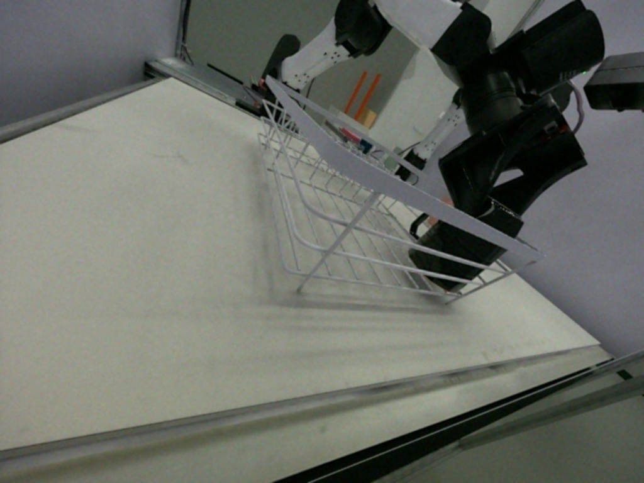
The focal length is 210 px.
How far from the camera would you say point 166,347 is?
111 mm

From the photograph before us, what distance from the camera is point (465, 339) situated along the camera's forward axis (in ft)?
0.842

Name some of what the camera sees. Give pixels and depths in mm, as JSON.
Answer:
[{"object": "white wire dish rack", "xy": [321, 145], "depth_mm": 112}]

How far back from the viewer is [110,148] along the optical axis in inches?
8.24

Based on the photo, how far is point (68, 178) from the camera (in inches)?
6.31

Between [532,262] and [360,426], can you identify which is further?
[532,262]

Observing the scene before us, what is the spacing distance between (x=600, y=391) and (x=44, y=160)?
1138 millimetres

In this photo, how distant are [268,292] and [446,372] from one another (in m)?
0.187

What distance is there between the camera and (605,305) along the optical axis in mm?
606

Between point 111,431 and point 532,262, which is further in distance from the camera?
point 532,262

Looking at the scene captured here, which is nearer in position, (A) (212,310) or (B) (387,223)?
(A) (212,310)

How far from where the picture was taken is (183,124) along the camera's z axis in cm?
34.2

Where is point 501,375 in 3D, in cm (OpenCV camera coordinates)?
(21.4, 15.9, 25.4)

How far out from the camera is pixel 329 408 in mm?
135

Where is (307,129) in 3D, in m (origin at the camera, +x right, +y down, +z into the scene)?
(-0.009, -0.071, 0.136)

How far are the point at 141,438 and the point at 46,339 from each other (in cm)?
6.0

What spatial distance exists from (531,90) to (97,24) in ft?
1.992

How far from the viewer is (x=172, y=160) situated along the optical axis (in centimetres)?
24.6
